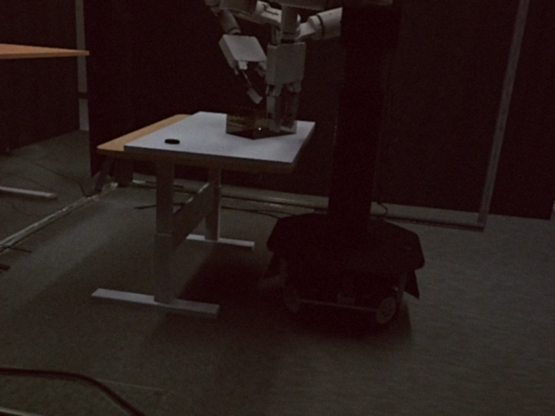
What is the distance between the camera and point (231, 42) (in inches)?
79.35

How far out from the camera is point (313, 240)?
189.4cm

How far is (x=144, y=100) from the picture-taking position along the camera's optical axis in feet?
11.043

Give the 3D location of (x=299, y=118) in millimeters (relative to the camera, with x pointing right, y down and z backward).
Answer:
(127, -516, -3195)

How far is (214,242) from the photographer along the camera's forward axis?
2.441 m

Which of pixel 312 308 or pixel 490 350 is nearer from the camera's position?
pixel 490 350

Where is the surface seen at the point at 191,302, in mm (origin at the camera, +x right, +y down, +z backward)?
(-294, 323, -1881)

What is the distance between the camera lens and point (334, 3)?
118.61 inches

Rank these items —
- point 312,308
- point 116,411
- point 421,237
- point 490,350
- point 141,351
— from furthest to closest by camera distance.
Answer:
point 421,237
point 312,308
point 490,350
point 141,351
point 116,411

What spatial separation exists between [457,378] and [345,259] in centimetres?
47.6

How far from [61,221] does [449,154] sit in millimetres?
2112

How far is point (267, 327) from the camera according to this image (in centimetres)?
181.3

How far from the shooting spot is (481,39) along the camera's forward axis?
2974 mm

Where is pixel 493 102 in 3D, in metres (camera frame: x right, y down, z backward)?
(1.201, -0.587, -3.065)

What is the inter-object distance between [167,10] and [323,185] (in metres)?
1.366

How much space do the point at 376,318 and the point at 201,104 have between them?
197.1cm

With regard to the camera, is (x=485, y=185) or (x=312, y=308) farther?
(x=485, y=185)

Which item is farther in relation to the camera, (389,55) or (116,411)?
(389,55)

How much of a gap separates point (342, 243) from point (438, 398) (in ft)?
1.860

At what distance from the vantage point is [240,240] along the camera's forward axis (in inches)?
97.23

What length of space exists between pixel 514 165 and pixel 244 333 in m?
2.103

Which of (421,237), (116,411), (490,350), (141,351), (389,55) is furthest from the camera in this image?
(389,55)

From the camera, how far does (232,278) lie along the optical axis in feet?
7.064
